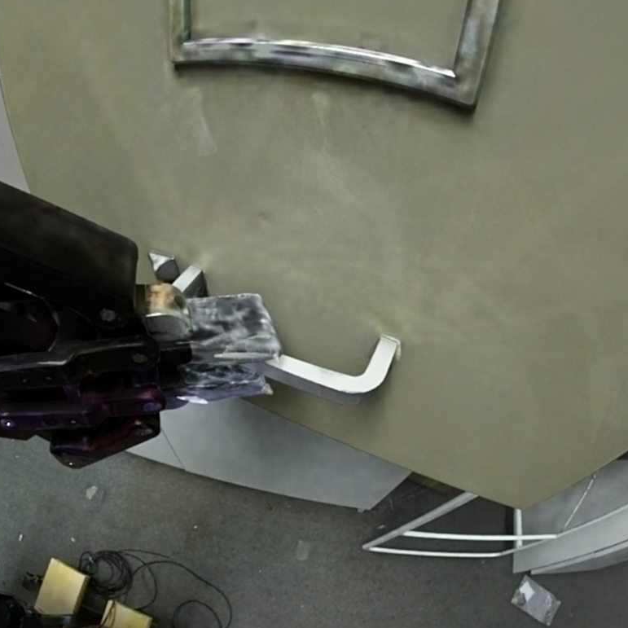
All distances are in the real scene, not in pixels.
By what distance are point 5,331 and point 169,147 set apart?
82 millimetres

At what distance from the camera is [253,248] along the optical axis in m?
0.129

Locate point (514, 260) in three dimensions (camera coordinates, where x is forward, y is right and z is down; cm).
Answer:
(9.2, 5.8, -1.6)

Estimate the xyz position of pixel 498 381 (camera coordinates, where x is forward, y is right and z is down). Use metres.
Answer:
(0.123, 0.071, 0.024)

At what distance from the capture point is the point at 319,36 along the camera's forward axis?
7.2 centimetres

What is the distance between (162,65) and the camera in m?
0.089

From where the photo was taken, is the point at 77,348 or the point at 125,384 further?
the point at 125,384

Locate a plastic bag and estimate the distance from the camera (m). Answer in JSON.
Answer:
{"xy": [543, 606], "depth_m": 0.828}

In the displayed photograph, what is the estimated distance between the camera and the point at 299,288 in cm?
13.4

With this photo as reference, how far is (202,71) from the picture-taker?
0.087 metres

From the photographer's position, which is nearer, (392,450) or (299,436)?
(392,450)

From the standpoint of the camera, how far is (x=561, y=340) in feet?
0.328

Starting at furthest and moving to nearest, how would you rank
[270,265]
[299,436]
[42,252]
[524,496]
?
[299,436]
[524,496]
[270,265]
[42,252]

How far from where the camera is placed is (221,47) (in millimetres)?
79

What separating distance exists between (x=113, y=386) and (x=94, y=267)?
0.052m

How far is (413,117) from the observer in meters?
0.079

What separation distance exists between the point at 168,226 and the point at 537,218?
13.3 centimetres

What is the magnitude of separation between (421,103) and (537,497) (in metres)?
0.207
